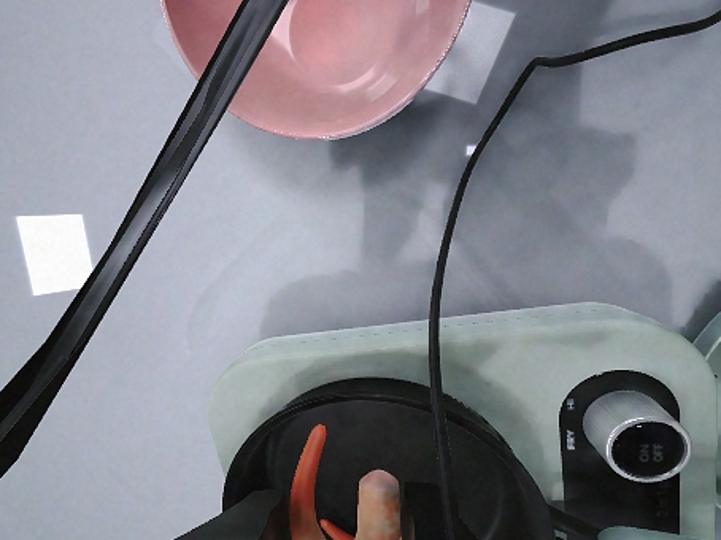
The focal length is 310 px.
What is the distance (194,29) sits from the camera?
14.3 cm

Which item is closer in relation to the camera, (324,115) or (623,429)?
(623,429)

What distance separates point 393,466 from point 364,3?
0.840 feet

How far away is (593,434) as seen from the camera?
14.0 cm

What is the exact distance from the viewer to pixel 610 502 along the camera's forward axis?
0.515ft

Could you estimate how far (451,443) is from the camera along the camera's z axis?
0.173 metres

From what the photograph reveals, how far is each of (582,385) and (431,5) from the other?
19.3cm

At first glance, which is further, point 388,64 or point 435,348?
point 388,64

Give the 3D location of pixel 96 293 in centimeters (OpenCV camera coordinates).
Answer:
(-2.7, 0.2, 3.2)

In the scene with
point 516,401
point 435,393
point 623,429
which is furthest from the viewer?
point 516,401

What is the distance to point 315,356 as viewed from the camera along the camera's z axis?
0.162 metres

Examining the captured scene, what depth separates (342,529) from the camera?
0.198 m

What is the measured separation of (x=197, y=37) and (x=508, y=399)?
0.228 m

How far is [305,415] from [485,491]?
0.109 metres

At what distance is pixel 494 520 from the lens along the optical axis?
7.11 inches

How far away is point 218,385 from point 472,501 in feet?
0.515

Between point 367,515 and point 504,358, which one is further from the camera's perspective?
point 504,358

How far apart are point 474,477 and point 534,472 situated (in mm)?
33

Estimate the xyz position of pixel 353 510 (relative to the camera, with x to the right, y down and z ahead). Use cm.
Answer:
(-0.4, 14.6, 19.3)

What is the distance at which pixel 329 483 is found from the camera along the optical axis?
191 millimetres

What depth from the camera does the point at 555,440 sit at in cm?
15.4

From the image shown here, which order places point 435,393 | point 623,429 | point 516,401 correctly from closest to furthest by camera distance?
point 435,393 < point 623,429 < point 516,401

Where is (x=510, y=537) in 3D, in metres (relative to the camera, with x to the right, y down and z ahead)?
(0.082, 0.146, 0.174)
